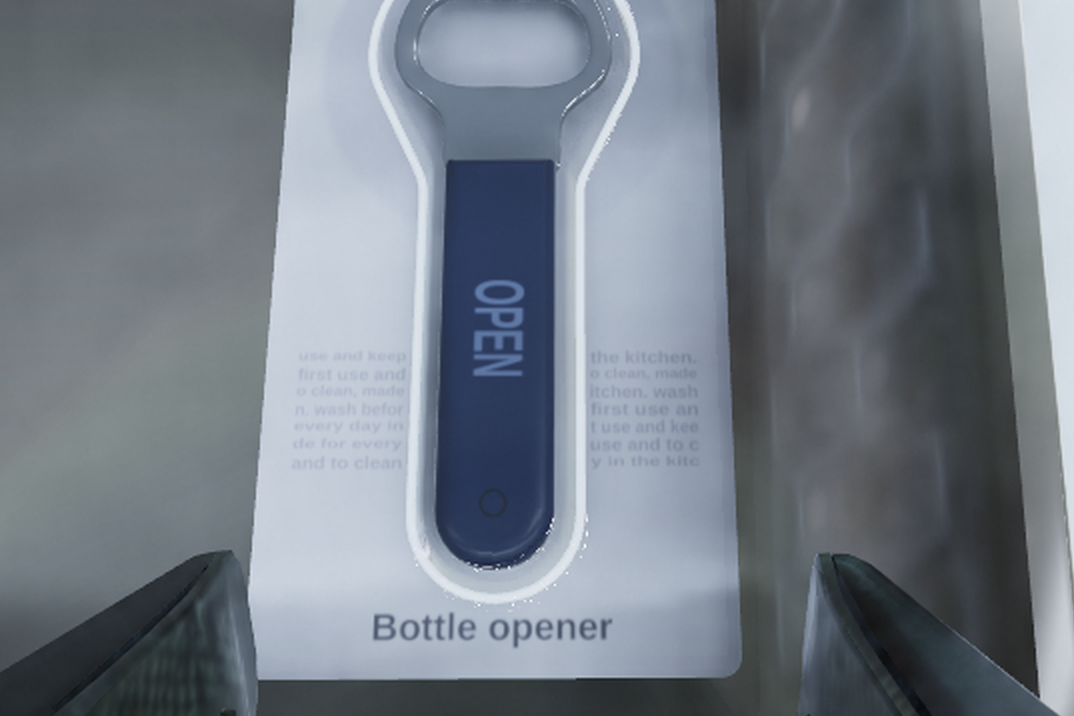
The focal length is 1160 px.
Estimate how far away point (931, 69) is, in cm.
14.0
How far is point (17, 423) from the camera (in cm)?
17.7
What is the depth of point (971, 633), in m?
0.121
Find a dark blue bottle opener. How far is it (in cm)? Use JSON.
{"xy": [523, 431], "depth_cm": 16.8}
